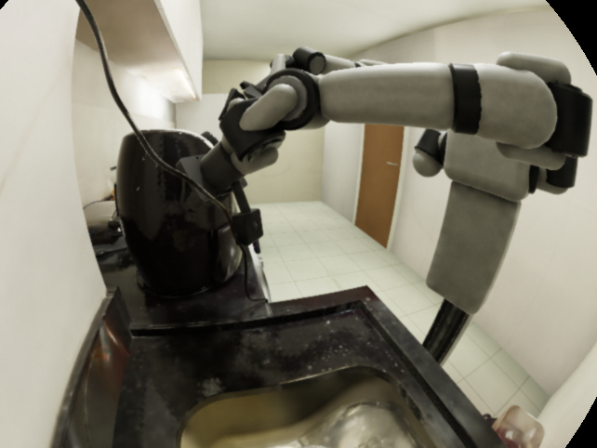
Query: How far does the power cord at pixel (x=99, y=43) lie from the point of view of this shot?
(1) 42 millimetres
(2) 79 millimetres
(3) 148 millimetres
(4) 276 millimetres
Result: 2
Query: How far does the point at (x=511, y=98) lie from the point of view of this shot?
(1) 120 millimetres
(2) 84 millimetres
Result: 1
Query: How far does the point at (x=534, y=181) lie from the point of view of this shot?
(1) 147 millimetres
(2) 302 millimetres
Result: 2
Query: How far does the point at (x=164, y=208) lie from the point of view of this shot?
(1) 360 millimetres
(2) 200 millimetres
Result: 1
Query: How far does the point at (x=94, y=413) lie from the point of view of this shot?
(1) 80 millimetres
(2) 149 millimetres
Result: 2
